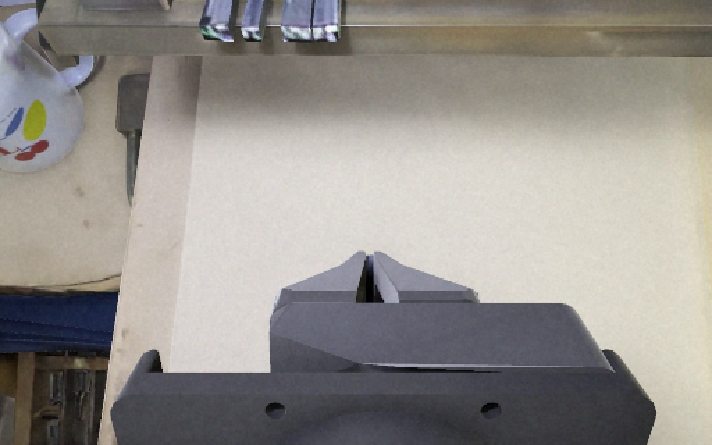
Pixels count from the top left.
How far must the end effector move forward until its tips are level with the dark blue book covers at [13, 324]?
That'd be 185 millimeters.
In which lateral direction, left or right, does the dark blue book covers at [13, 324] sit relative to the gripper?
Confirmed: left.
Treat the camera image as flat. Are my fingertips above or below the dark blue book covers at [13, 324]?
In the camera image, the fingertips are above the dark blue book covers at [13, 324].
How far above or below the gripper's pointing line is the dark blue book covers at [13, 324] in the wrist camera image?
Looks like 165 millimeters down.
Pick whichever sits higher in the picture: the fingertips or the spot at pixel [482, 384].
In the picture, the fingertips appear higher than the spot at pixel [482, 384].
